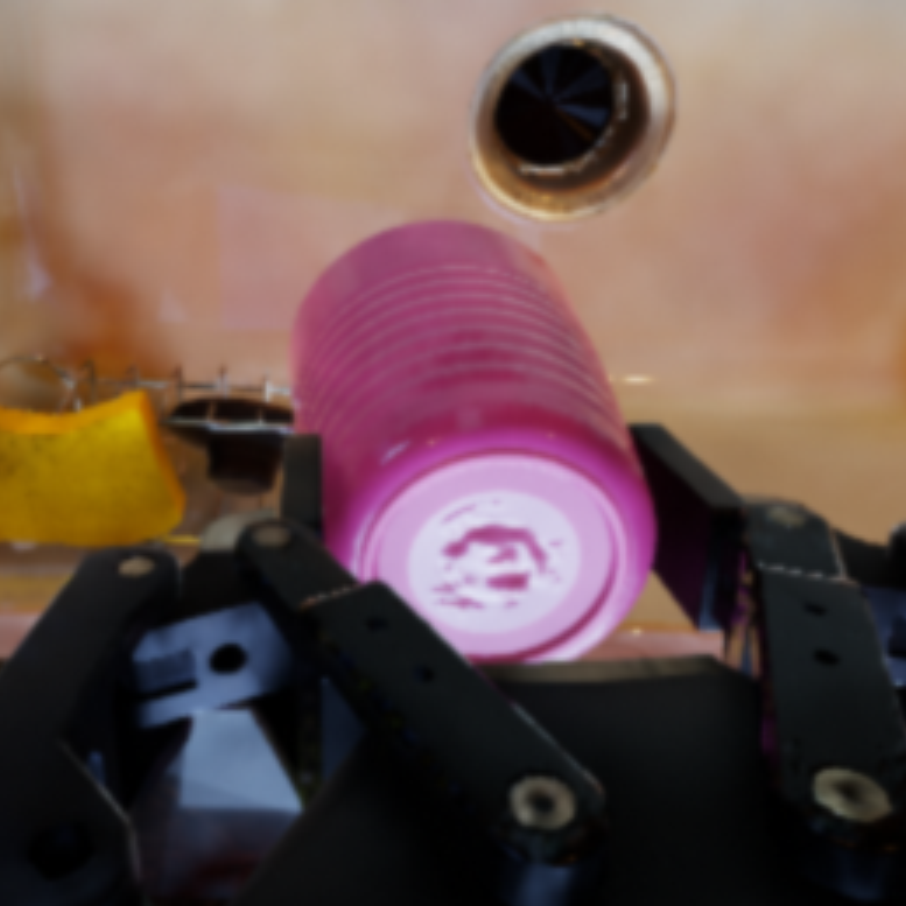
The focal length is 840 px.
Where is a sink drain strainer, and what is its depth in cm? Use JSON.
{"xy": [543, 113], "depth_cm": 52.5}
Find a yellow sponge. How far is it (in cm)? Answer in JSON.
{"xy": [47, 459], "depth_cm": 36.4}
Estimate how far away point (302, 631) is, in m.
0.097
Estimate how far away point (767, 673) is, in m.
0.084
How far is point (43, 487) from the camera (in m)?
0.373
